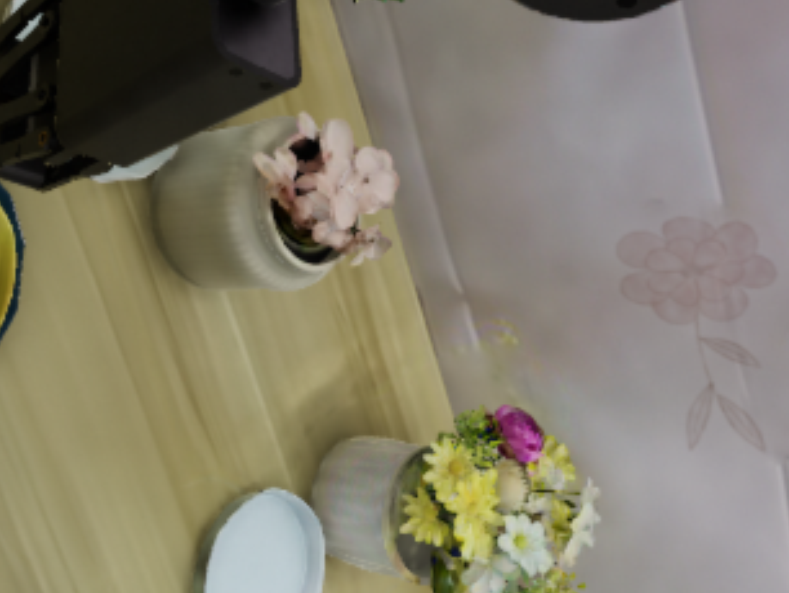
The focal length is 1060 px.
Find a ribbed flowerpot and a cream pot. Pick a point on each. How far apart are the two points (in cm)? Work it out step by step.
Ribbed flowerpot: at (406, 488), depth ≈ 71.3 cm
Cream pot: at (300, 212), depth ≈ 58.5 cm
Gap across the image ≈ 20.5 cm
Depth gap = 71.3 - 58.5 = 12.8 cm
Total distance = sqrt(gap across the image^2 + depth gap^2) = sqrt(20.5^2 + 12.8^2) = 24.2 cm
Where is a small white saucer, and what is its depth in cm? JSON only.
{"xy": [248, 591], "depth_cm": 69.2}
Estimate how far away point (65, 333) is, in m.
0.610
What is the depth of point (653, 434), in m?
0.765
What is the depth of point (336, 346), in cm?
76.9
